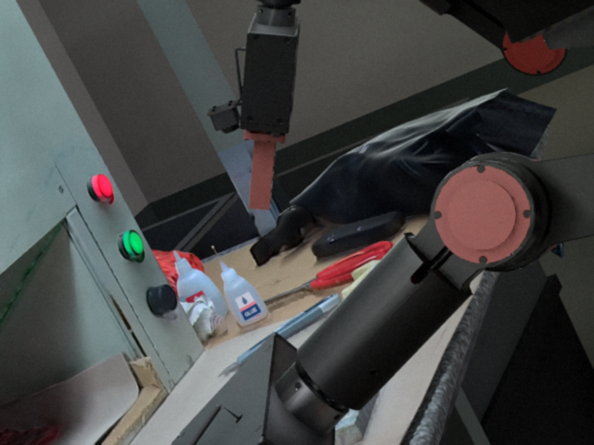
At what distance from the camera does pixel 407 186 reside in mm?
1878

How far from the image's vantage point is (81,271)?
1.713 metres

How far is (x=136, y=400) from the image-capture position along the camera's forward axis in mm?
1703

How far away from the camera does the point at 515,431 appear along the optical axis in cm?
249.0

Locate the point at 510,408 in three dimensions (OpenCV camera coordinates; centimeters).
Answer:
(30.4, 26.6, 249.9)

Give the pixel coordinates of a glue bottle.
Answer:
(241,298)

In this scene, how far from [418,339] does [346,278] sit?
939 mm

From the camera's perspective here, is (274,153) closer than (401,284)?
No

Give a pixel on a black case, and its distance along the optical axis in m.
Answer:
(375, 227), 1.895 m

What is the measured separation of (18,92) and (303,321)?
0.357 m

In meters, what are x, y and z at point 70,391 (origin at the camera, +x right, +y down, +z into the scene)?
(-0.229, 0.171, 1.763)

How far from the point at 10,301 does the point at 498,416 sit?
0.906 metres

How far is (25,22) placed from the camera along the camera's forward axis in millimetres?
1744

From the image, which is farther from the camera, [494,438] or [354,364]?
[494,438]

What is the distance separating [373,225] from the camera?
1.903 metres

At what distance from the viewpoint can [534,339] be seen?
264.8 cm

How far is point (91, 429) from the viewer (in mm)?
1711

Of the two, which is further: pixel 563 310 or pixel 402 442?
pixel 563 310

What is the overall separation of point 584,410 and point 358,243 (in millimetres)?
973
